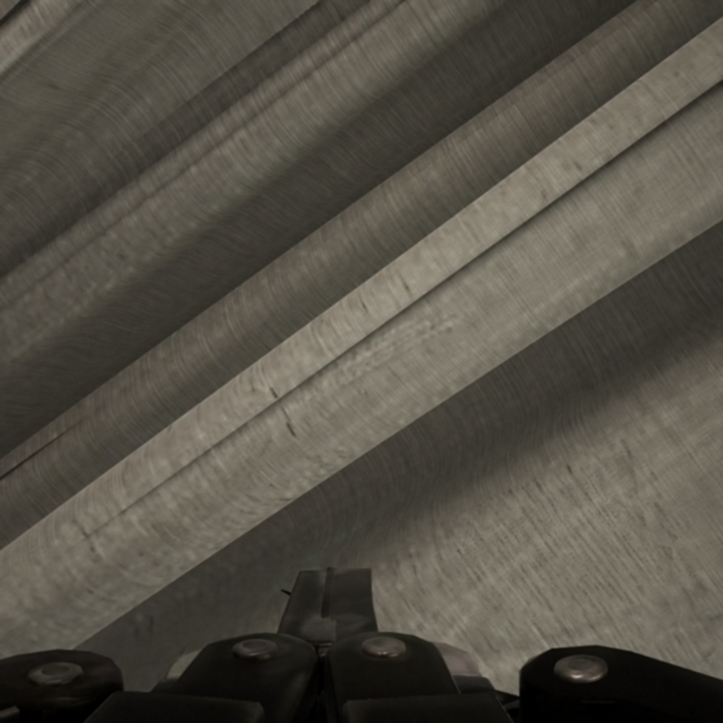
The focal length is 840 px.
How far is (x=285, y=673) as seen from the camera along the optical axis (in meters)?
0.078

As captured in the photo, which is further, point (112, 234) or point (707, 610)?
point (112, 234)

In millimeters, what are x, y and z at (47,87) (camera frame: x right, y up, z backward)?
(-173, 151, -462)

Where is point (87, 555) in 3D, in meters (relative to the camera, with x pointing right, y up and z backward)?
(-0.138, -0.097, -0.419)

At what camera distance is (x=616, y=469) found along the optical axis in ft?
1.259

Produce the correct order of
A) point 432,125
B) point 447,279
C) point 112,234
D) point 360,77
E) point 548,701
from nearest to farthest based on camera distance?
point 548,701
point 447,279
point 360,77
point 112,234
point 432,125

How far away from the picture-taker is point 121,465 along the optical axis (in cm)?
42.4

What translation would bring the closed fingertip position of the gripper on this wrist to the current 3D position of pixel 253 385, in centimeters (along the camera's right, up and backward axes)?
(-4.7, 3.1, -26.4)

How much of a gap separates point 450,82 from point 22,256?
308 millimetres

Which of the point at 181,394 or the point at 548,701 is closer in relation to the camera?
the point at 548,701

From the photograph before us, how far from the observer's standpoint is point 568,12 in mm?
503

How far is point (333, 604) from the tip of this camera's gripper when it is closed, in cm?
2.4

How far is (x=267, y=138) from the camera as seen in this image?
481mm

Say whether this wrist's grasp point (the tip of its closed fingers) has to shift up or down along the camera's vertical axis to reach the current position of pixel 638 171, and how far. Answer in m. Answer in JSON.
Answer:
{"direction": "up", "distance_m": 0.120}

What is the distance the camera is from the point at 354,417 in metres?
0.383

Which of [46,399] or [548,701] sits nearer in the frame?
[548,701]

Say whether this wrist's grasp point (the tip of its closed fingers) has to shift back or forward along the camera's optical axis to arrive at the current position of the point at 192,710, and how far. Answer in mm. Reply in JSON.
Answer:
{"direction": "back", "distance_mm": 69}

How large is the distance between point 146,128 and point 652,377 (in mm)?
344

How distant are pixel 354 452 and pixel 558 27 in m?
0.298

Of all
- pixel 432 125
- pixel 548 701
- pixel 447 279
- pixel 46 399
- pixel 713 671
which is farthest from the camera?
pixel 46 399

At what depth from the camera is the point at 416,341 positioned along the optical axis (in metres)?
0.369

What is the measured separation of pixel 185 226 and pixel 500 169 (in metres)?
0.193

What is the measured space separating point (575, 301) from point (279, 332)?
206 millimetres

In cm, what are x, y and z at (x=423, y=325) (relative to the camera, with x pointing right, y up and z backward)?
(2.7, 1.6, -36.8)

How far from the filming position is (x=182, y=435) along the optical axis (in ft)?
1.330

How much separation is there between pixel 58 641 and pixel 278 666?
0.413 meters

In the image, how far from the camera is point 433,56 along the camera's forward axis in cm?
48.6
